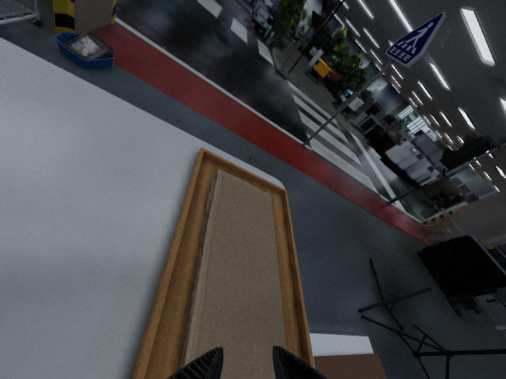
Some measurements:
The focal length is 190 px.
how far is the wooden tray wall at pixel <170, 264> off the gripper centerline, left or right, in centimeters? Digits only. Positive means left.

11.0

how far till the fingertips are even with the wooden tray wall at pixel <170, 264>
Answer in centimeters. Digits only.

13.5

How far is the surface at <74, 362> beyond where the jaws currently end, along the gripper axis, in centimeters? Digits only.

6.1

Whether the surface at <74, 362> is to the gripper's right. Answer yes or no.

No.

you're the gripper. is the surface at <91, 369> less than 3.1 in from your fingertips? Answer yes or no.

No.

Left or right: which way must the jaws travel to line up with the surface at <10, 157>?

left

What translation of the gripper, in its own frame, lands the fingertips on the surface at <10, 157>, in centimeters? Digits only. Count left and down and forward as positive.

(30.8, -15.3, 11.4)

